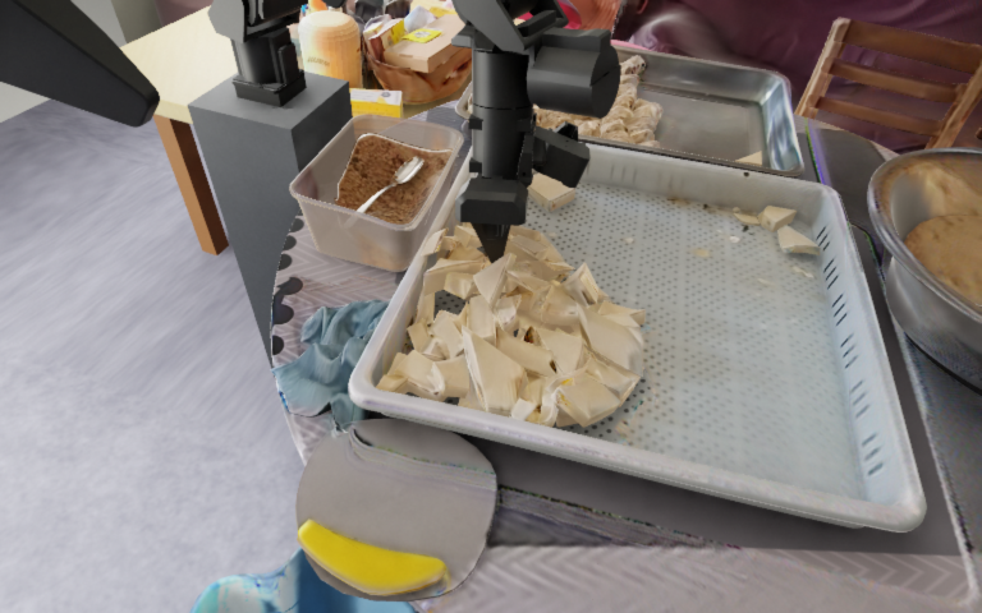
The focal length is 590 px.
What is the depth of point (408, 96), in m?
1.20
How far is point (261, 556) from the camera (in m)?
1.09
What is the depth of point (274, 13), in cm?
63.5
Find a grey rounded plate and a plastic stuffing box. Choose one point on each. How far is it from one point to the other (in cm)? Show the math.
Grey rounded plate: pixel (368, 520), depth ≈ 46.2 cm
Plastic stuffing box: pixel (394, 245), depth ≈ 62.9 cm
Offset in the image plane ≈ 23.2 cm
Depth offset = 62.9 - 46.2 = 16.7 cm
Distance = √(offset in the image plane² + depth offset²) = √(23.2² + 16.7²) = 28.6 cm
